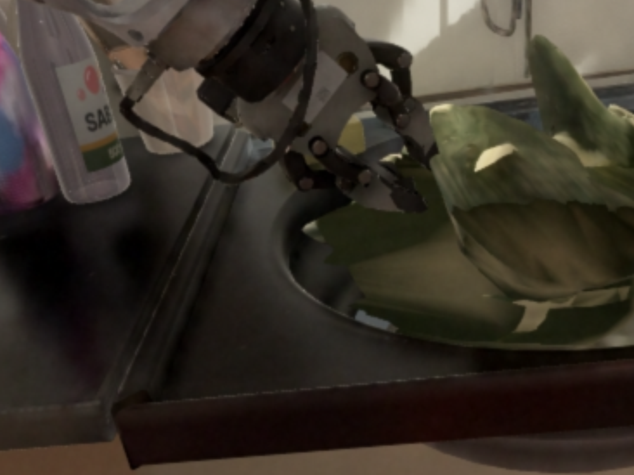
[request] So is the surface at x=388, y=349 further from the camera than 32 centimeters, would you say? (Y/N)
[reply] Y
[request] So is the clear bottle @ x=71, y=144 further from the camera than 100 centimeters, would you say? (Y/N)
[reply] N
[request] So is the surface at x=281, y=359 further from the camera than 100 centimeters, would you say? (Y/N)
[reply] N
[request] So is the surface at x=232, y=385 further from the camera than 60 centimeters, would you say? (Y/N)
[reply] N
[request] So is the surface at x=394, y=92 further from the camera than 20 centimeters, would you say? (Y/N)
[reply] Y
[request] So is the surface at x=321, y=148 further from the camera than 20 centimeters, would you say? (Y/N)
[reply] Y
